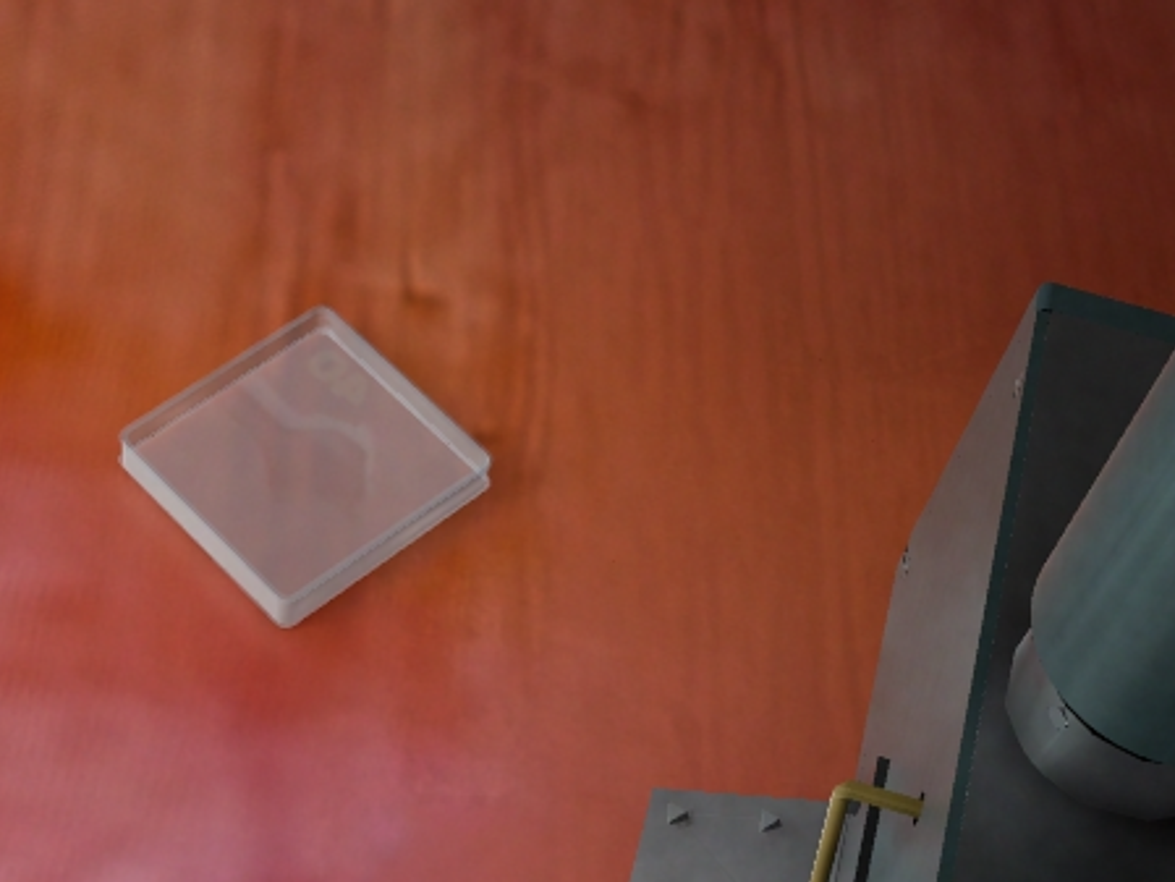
Prompt: width check, the clear plastic lid vs 13 centimetres: is it wider
Response: no

